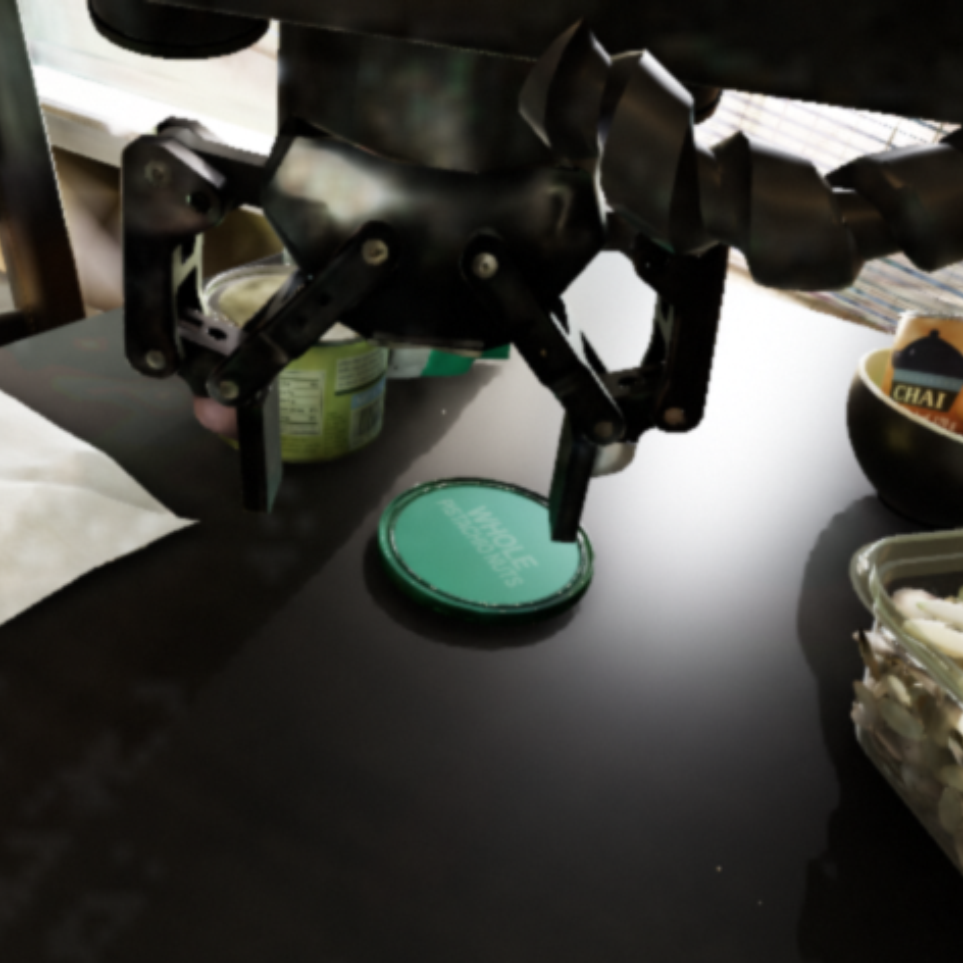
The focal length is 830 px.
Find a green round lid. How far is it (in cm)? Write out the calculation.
Position in the image: (511, 558)
Endpoints: (377, 533), (593, 569)
Apparent size = sqrt((593 - 377)^2 + (569 - 533)^2) = 219 px
Actual size: about 9.0 cm
Distance = focal length * actual size / apparent size = 830 * 9.0 / 219 = 34.1 cm
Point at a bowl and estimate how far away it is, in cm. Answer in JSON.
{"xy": [949, 466], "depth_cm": 37.6}
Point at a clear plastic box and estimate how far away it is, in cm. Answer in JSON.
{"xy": [941, 704], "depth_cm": 24.8}
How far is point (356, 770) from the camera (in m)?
0.25
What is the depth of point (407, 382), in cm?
46.6
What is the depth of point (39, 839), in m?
0.22
